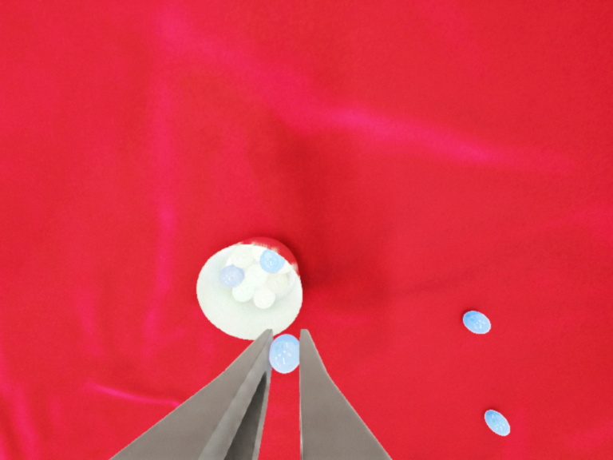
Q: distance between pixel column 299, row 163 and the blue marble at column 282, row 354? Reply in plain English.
The distance separating pixel column 299, row 163 and the blue marble at column 282, row 354 is roughly 95mm.
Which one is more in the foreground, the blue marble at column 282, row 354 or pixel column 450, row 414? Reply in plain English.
Between the blue marble at column 282, row 354 and pixel column 450, row 414, the one that comes first in depth is the blue marble at column 282, row 354.
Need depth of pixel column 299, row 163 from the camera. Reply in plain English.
In this image, the depth of pixel column 299, row 163 is roughly 109mm.
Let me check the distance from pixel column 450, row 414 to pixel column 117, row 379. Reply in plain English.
Pixel column 117, row 379 lies at a distance from pixel column 450, row 414 of about 264mm.
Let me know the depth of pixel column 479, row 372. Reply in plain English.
The distance from the camera to pixel column 479, row 372 is 141mm.
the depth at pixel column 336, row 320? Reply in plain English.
The image puts pixel column 336, row 320 at a depth of 132mm.
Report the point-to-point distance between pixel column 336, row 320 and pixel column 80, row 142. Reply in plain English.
A straight line from pixel column 336, row 320 to pixel column 80, row 142 would be 192mm long.
